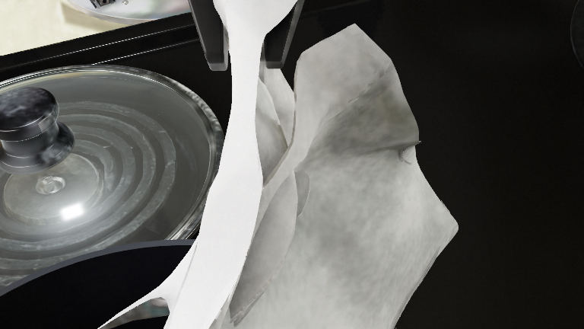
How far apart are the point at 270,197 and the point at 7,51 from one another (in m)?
0.67

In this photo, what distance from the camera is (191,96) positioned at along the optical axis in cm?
53.0

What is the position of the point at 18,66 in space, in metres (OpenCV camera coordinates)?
(-0.183, -0.065, 0.589)

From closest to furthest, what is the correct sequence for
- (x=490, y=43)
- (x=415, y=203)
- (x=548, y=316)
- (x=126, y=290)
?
1. (x=415, y=203)
2. (x=126, y=290)
3. (x=548, y=316)
4. (x=490, y=43)

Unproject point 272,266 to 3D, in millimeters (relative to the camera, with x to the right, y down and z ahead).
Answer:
(-4, 21, 181)

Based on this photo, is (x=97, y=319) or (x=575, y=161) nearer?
(x=97, y=319)

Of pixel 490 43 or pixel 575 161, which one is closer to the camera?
pixel 575 161

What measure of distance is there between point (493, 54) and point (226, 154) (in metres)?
0.42

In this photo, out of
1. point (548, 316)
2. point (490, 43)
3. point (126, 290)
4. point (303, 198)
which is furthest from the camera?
point (490, 43)

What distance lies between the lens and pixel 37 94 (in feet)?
1.52

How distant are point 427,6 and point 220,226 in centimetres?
46.6

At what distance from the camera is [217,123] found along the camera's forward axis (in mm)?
508

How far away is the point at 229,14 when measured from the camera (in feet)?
0.60

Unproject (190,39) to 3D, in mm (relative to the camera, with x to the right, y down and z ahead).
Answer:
(-70, -86, 606)

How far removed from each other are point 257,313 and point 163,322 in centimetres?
18.6

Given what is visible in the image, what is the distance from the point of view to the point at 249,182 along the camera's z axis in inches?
6.85

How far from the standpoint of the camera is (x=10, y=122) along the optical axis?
44.9cm

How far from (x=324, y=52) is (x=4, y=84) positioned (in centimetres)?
42.2

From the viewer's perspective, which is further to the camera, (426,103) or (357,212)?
(426,103)

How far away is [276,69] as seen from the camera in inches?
8.75

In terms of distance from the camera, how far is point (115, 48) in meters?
0.60

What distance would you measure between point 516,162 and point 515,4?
161 millimetres

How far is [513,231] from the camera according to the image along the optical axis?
1.479 feet
